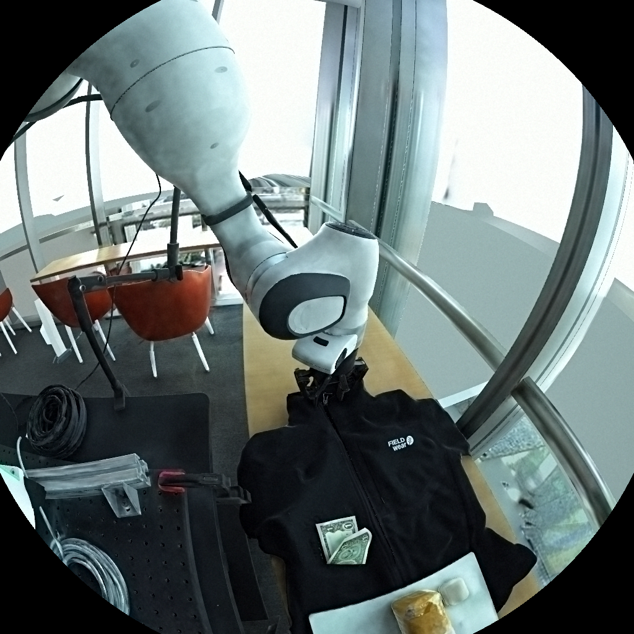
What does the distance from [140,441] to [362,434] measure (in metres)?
0.415

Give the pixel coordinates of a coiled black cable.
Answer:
(77, 426)

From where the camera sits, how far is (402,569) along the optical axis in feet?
0.740

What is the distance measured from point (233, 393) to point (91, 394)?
1077 mm

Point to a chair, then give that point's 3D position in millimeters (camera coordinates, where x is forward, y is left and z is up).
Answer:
(168,303), at (1138, 799, 75)

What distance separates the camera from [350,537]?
0.257m

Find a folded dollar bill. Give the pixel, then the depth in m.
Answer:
(340,537), 0.279 m

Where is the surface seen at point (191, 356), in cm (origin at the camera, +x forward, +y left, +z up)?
(154.3, 88.2, -27.6)

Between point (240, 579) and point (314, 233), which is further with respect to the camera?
point (314, 233)

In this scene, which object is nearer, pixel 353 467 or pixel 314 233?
pixel 353 467

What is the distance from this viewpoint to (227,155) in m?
0.167

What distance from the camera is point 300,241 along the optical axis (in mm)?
1497

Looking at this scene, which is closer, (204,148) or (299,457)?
(204,148)

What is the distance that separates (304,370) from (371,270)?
0.744ft

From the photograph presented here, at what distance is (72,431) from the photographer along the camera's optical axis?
0.230m

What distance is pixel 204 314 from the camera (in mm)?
1362

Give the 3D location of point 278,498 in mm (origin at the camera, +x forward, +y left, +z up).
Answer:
(334, 65, -312)

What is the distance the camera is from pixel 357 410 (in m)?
0.490

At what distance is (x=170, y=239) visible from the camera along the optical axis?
16.44 inches

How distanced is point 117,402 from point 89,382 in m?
1.565
